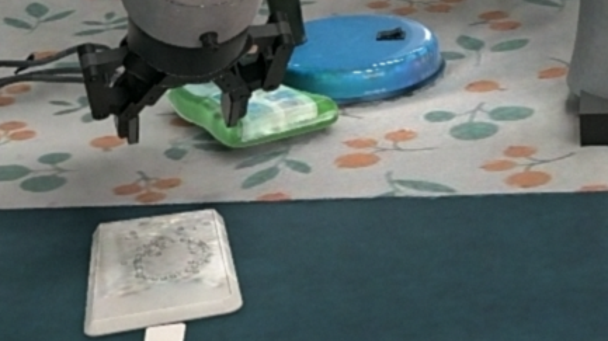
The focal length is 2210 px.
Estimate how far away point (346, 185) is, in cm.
146.9
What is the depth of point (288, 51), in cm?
140.0
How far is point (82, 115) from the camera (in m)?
1.654
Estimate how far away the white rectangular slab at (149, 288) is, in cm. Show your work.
Physical size ≈ 9.1 cm
Edges: (87, 297), (236, 277)
Apparent size = √((236 - 87)² + (297 - 277)²) = 150 px
Depth = focal length × physical size / apparent size = 2210 × 9.1 / 150 = 134.1 cm
